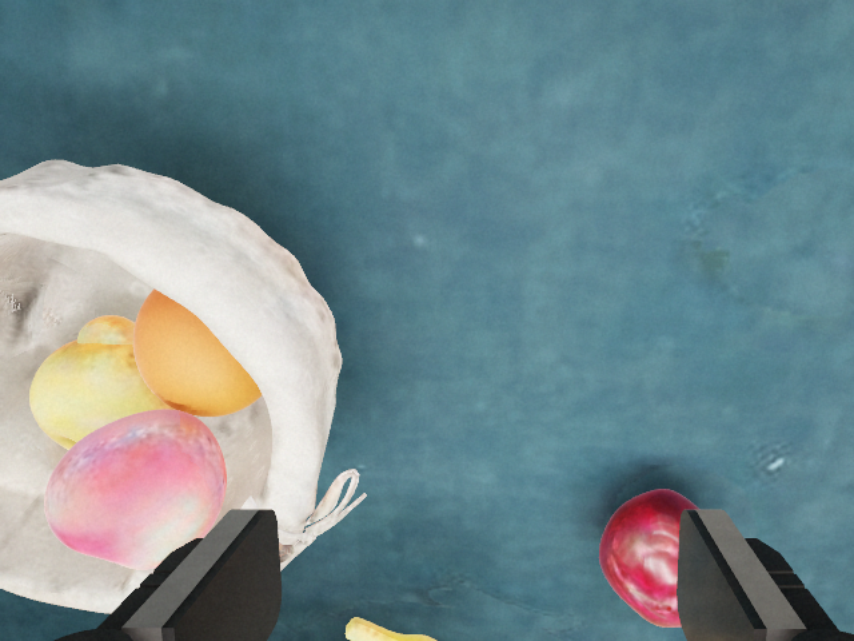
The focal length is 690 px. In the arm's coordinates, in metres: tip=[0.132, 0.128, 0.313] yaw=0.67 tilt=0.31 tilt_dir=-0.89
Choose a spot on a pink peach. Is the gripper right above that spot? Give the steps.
Pink peach: at (158, 506)
Where the gripper would land: (499, 159)
Offset right in the image ~ -0.154 m
Offset up in the image ~ -0.123 m
Image right, in the arm's axes = (cos(yaw), sin(yaw)) = (cos(0.67), sin(0.67)) = (0.784, 0.621)
Image up, in the arm's axes = (-sin(yaw), cos(yaw)) = (-0.621, 0.784)
Move = offset right * image right + offset up * image up = -0.154 * (0.784, 0.621) + (-0.123) * (-0.621, 0.784) = (-0.044, -0.192) m
New position = tip + move = (0.132, 0.128) + (-0.044, -0.192) = (0.088, -0.064) m
Length of the move = sqrt((-0.044)**2 + (-0.192)**2) = 0.197 m
Lined up (within 0.02 m)? 0.197 >= 0.02, so no
